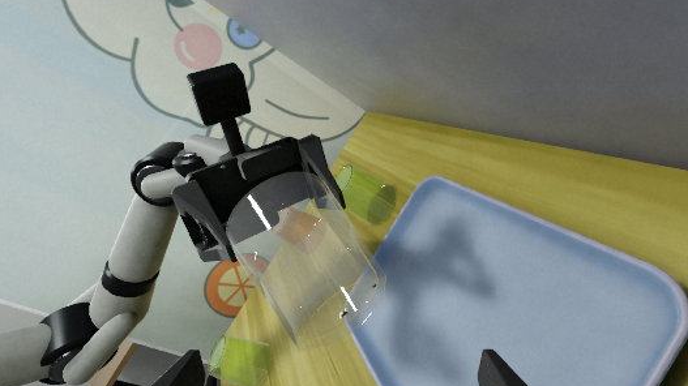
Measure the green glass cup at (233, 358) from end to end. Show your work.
Physical span ≈ 9.8 cm
Opposite edges: (211, 351), (267, 370)
Span in pixels = √((267 − 211)² + (370 − 351)²) = 59 px
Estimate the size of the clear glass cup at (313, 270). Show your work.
Physical span ≈ 11.1 cm
Opposite edges: (257, 185), (353, 329)
Span in pixels = √((353 − 257)² + (329 − 185)²) = 173 px
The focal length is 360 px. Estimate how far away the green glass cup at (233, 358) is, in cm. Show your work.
Depth = focal length × physical span ÷ span in pixels = 360 × 9.8 ÷ 59 = 59.8 cm
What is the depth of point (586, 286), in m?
0.27
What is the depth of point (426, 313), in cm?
37.1
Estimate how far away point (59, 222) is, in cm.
65.7
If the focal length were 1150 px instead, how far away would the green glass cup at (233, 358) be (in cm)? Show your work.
Depth = focal length × physical span ÷ span in pixels = 1150 × 9.8 ÷ 59 = 191.0 cm
